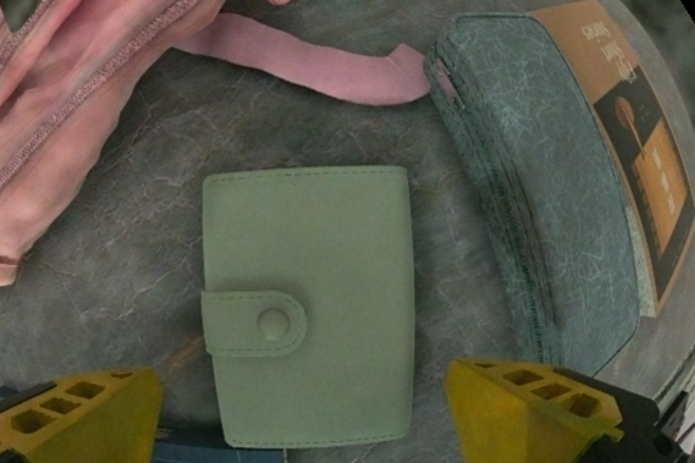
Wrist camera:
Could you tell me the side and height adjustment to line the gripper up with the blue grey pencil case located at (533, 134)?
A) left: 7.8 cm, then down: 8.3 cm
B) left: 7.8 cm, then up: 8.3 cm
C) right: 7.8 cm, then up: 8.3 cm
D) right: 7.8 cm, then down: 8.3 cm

C)

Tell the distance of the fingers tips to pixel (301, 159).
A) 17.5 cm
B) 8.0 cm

B)

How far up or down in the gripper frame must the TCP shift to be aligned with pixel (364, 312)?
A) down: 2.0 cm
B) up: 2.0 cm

B)

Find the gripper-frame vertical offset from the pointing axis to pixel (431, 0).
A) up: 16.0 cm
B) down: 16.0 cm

A)

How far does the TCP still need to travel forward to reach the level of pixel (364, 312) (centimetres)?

0.9 cm

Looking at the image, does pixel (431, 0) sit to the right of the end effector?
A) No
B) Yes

B)

